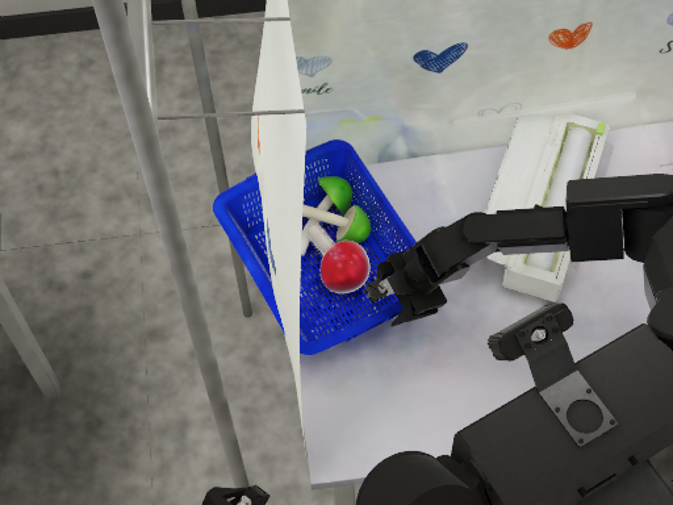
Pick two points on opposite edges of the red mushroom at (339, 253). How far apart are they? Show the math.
True size: about 7.3 cm
Edges: (320, 261), (361, 246)
Size in the image = sqrt((361 - 320)^2 + (261 - 246)^2) = 44 px
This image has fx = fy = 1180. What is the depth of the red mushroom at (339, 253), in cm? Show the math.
Depth = focal length * true size / size in the image = 1180 * 7.3 / 44 = 195.8 cm
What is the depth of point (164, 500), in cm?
262.7
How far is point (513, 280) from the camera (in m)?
2.002
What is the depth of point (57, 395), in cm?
274.7
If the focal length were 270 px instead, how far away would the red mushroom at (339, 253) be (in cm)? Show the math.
Depth = focal length * true size / size in the image = 270 * 7.3 / 44 = 44.8 cm
